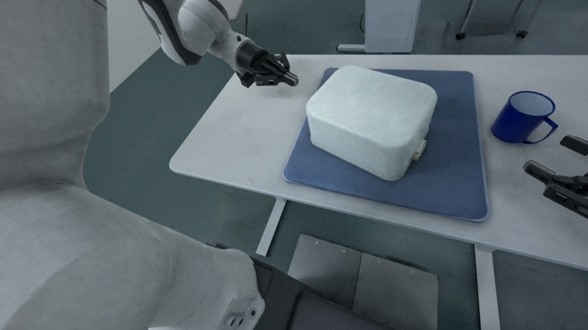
How far does the blue mat seen at <430, 184> sit from the blue cup seen at <523, 121>? Answer in centimetres. Leave out the unit. 21.9
Compute the depth of the blue cup in camera coordinates. Answer in centimetres. Leave out the unit. 45.6
Set the gripper width for the white box: how wide is it? Answer in centimetres. Leave out the unit. 26.9
